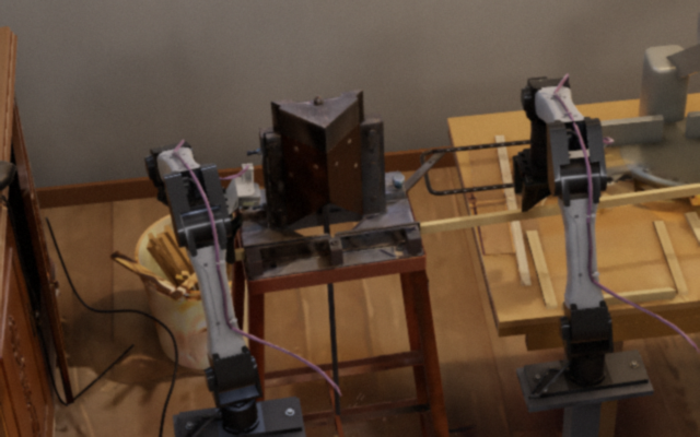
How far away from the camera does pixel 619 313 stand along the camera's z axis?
337.0 centimetres

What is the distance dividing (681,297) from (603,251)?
0.195 m

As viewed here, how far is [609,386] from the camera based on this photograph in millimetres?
3058

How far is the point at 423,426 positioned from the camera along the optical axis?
4.086m

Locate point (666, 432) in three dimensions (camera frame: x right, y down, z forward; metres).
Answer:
(0.764, 0.516, 4.180)

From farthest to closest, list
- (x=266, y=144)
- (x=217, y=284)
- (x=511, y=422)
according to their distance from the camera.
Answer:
(x=511, y=422)
(x=266, y=144)
(x=217, y=284)

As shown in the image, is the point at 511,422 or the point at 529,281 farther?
the point at 511,422

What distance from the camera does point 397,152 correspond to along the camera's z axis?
4892 mm

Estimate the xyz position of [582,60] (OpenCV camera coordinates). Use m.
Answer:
(0.639, -0.434, 4.759)

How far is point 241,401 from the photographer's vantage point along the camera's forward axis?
2968mm

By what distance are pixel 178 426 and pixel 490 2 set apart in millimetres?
1942

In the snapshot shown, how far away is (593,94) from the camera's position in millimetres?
4843

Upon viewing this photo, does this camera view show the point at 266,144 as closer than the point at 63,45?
Yes

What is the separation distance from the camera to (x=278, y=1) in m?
4.515

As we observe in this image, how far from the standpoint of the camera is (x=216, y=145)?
15.781ft

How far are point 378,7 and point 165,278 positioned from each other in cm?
90.6

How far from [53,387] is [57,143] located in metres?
0.803
